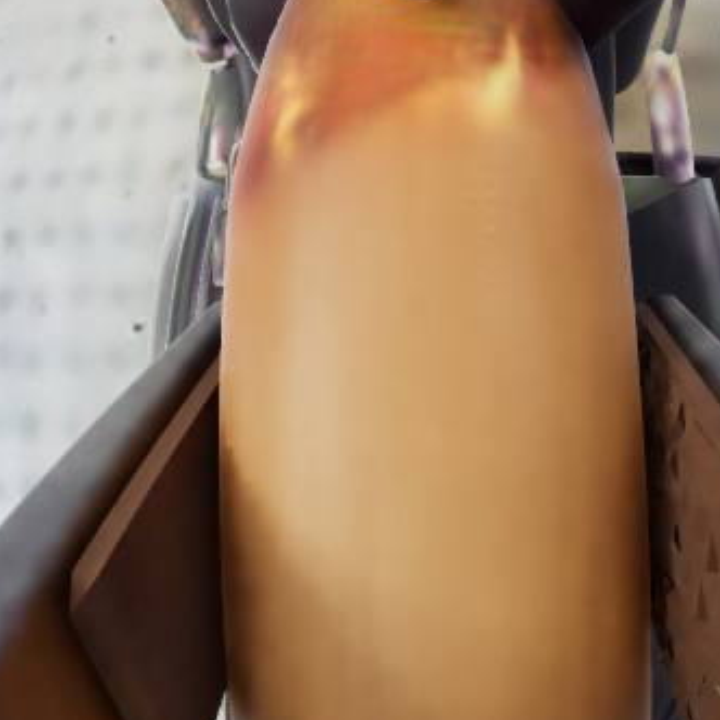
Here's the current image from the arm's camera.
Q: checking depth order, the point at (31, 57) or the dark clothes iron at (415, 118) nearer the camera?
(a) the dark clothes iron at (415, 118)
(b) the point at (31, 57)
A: a
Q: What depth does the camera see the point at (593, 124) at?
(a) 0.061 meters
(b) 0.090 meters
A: a
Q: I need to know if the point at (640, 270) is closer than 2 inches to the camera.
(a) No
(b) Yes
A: a
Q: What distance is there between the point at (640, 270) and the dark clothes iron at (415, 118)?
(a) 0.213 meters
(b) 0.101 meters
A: b
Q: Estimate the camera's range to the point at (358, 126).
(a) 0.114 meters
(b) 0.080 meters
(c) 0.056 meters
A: c
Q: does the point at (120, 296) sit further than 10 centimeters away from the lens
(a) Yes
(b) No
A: a
